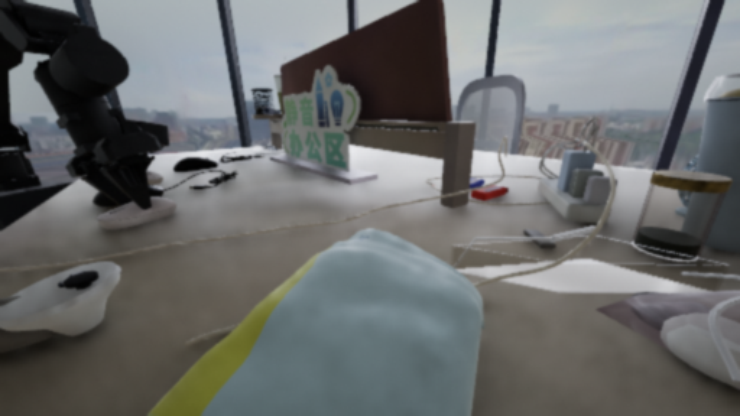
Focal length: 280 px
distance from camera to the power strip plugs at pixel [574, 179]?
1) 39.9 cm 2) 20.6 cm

1) 39.9 cm

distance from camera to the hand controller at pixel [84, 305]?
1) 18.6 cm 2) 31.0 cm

1) 18.6 cm

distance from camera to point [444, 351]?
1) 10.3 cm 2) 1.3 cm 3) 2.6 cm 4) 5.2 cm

1) 10.3 cm

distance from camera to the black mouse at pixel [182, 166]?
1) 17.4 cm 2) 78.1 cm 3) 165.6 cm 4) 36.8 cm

2) 78.1 cm

